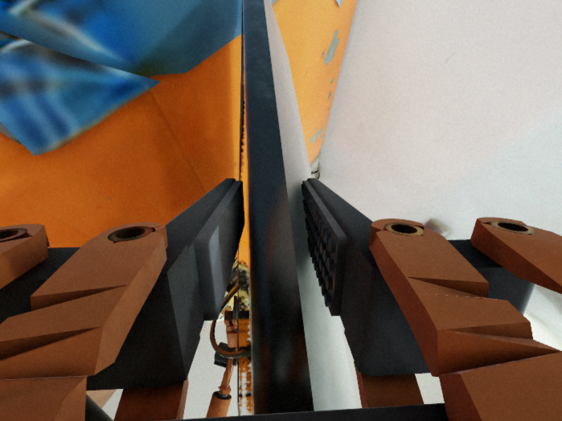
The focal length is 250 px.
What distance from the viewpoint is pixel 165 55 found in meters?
0.198

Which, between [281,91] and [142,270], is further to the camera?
[281,91]

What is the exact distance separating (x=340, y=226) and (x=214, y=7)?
24.0cm

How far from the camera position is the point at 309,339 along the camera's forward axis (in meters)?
0.061

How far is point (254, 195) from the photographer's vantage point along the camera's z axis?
79 millimetres

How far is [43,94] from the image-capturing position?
144mm

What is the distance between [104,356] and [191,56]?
0.834ft

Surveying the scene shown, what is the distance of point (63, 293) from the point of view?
0.025 meters

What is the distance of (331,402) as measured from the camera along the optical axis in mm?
62

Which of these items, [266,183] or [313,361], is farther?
[266,183]

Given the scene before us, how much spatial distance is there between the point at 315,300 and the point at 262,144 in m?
0.057

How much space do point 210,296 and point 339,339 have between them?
62 millimetres

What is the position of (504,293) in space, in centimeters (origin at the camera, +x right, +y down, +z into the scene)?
(3.6, 1.4, 3.9)

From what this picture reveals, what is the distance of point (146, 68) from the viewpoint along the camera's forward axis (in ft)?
0.643

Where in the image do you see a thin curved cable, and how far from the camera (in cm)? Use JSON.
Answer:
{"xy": [219, 353], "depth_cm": 26.2}

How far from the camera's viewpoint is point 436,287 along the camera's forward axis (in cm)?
2.6

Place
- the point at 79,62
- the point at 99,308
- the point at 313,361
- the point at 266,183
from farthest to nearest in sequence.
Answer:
the point at 79,62
the point at 266,183
the point at 313,361
the point at 99,308

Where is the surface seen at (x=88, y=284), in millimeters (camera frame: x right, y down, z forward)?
(-20, 8, 26)
